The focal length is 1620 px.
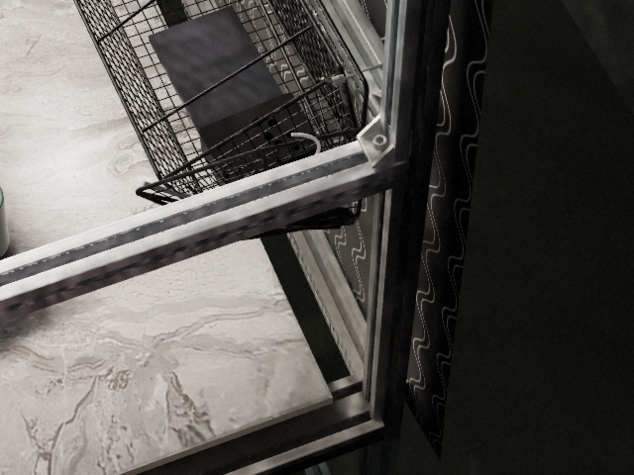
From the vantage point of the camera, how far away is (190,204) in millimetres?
1089

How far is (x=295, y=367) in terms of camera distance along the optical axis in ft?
4.823

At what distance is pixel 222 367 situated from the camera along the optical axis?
57.89 inches

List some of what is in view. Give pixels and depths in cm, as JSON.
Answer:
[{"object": "large black wire basket", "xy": [341, 79], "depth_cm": 114.0}, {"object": "small black wire basket", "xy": [300, 142], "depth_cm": 111.0}]

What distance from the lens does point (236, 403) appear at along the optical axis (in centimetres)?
145.2

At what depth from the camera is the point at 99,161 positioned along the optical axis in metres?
1.590

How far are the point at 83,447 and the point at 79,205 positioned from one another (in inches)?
10.07

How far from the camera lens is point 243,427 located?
1.439 metres

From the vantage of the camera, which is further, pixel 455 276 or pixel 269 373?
pixel 269 373

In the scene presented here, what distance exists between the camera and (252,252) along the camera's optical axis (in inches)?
60.41

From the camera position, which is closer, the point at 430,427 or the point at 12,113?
the point at 430,427

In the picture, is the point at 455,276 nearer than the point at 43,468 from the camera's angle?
Yes

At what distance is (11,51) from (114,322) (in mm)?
340

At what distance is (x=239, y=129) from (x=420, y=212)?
0.529 ft

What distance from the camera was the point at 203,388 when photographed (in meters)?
1.460

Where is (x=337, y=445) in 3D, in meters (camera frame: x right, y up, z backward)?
(0.018, -0.187, -1.453)

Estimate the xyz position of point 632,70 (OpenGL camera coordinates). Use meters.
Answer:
(0.336, 0.178, -1.724)

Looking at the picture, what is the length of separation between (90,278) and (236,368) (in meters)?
0.404
